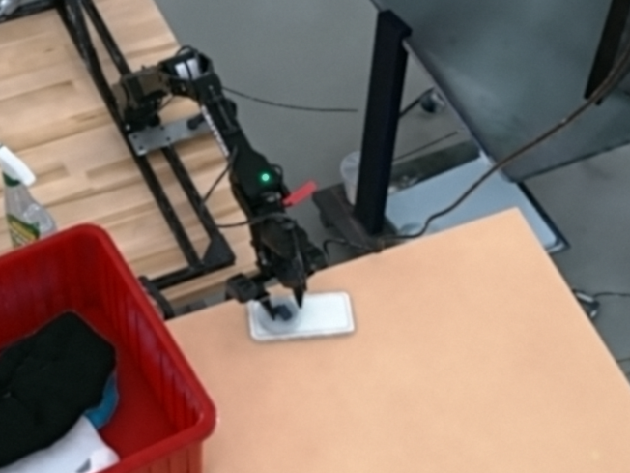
Which lies at the greater depth: point (308, 54) or the black laundry cloth located at (65, 366)? Answer: point (308, 54)
From where this photo was taken, how far away is point (147, 299)? No need to be exact. Answer: 2.3m
hey which is further back, the white rectangular tray located at (329, 322) or point (612, 222) Answer: point (612, 222)
Where along the depth axis is point (60, 223), counting from the camera? No need to be exact. Answer: 2.7m
In this photo, does point (148, 307) lie less than 3m from the point the shot was taken from? Answer: yep
Where along the depth axis is point (100, 182), counting from the camera? No need to be exact. Answer: 2.7m
